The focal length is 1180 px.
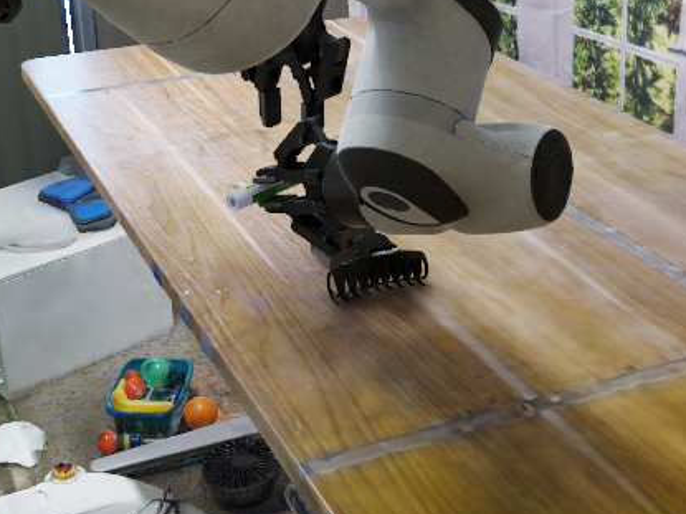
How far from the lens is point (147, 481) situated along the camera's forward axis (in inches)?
91.62

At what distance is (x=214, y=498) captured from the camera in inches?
88.76

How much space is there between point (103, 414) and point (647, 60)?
1448mm

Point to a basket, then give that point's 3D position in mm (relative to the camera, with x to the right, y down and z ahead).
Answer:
[174, 418], at (-351, 337, 2442)

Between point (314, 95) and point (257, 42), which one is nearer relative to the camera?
point (257, 42)

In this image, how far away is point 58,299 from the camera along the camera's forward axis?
8.551 ft

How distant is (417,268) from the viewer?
1198 mm

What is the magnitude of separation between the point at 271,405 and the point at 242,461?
1.292m

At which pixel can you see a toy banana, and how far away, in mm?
[142, 407], 2419 mm

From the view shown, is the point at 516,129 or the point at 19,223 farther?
the point at 19,223

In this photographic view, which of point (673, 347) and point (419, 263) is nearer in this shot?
point (673, 347)

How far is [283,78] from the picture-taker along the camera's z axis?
185.6cm

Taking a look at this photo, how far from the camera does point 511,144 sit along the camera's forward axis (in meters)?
0.866

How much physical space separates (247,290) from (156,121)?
0.552m

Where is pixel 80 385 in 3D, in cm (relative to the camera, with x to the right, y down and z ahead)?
(-59.4, 29.2, 265.0)

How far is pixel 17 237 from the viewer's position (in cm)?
268.3

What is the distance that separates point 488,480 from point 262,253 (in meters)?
0.455

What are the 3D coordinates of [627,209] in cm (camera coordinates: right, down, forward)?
(32.9, -5.6, 138.1)

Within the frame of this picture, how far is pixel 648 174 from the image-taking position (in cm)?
147.6

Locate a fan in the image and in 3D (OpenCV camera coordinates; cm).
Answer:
(225,466), at (-22.6, 40.4, 226.5)
